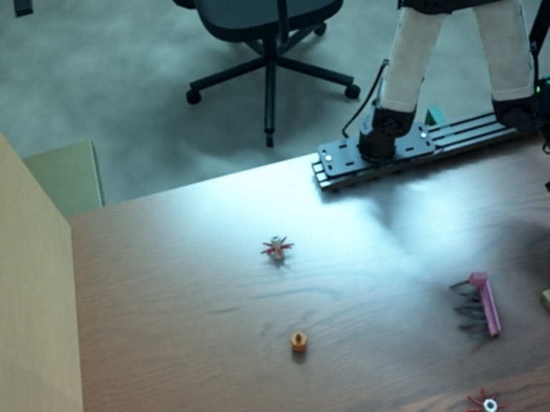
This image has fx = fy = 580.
Query: Camera distance of the point at 546,280?
Result: In camera coordinates, the point at 546,280 has a depth of 920 mm.
Query: Of the pink spiked bar seen at 478,279 and the point at 210,53, which is a longer way from the camera?
Result: Of the pink spiked bar seen at 478,279 and the point at 210,53, the one sitting further away is the point at 210,53.
Query: The orange octagonal block seen at 298,345: more than 2000 mm from the lens or not? Reply YES or NO.
Result: NO
Query: How much is the distance from the pink spiked bar seen at 478,279 to the spiked cylinder seen at 278,247?
Result: The pink spiked bar seen at 478,279 and the spiked cylinder seen at 278,247 are 315 mm apart.
